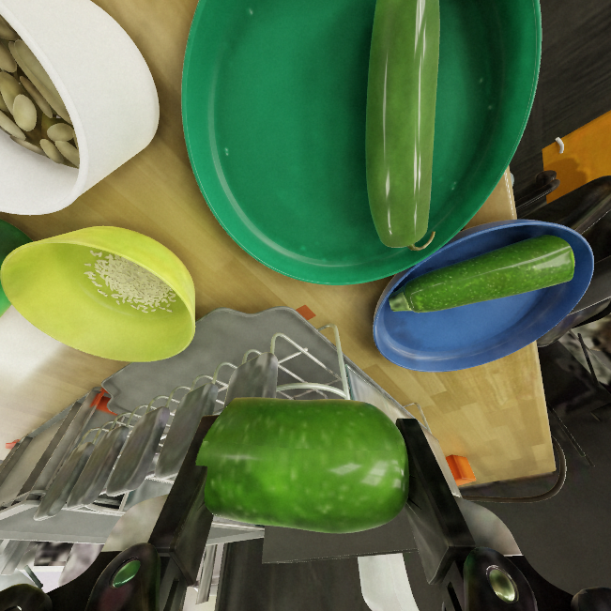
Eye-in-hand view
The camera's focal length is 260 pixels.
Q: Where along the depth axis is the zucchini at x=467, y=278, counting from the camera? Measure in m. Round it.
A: 0.20 meters
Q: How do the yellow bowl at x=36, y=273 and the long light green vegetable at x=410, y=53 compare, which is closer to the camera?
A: The long light green vegetable
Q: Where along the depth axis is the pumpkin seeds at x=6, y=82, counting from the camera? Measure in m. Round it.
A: 0.10 meters
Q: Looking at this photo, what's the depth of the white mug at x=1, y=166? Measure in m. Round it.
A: 0.11 meters
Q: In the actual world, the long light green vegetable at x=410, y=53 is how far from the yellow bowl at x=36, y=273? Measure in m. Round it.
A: 0.26 meters
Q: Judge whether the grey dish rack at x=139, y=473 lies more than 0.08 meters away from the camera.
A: Yes
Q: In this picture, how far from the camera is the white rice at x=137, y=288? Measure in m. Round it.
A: 0.23 meters
